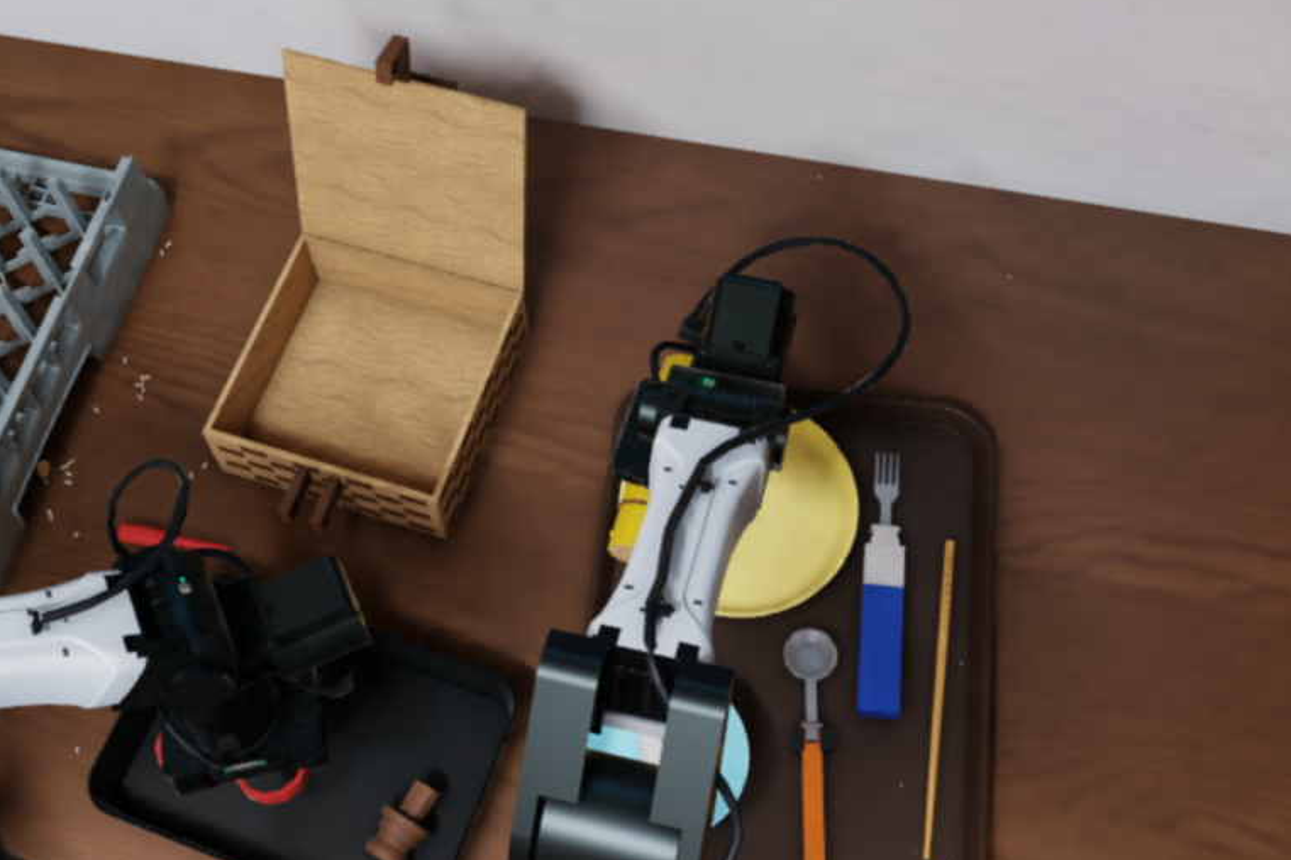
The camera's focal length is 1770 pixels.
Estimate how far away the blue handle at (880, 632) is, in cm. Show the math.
Physical span ~ 9.7 cm
Opposite edges: (877, 717), (883, 585)
Apparent span = sqrt((883 - 877)**2 + (717 - 585)**2) = 132 px
Depth = focal length * physical span / apparent span = 1770 * 9.7 / 132 = 130.1 cm
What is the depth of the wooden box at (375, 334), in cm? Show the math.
Physical span ~ 34.3 cm
Opposite edges: (340, 506), (430, 76)
Apparent span = sqrt((430 - 340)**2 + (506 - 76)**2) = 439 px
Depth = focal length * physical span / apparent span = 1770 * 34.3 / 439 = 138.3 cm
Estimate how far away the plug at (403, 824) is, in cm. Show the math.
Physical span ~ 5.9 cm
Opposite edges: (380, 859), (430, 785)
Apparent span = sqrt((430 - 380)**2 + (859 - 785)**2) = 89 px
Depth = focal length * physical span / apparent span = 1770 * 5.9 / 89 = 117.3 cm
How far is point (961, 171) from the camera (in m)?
1.524
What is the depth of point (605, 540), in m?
1.354
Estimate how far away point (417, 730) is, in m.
1.294
